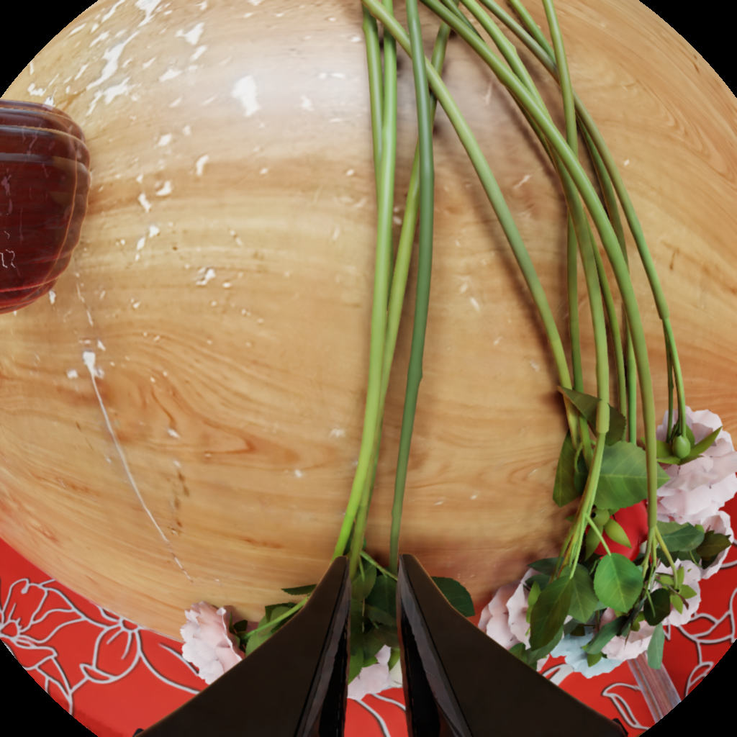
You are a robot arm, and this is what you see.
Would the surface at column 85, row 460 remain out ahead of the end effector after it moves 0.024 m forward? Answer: yes
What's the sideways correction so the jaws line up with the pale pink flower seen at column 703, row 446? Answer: 0.169 m right
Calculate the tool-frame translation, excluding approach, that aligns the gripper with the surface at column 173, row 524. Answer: 0.121 m left, 0.045 m down
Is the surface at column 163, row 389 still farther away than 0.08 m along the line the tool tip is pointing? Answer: no
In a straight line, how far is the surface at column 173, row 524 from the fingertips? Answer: about 0.141 m
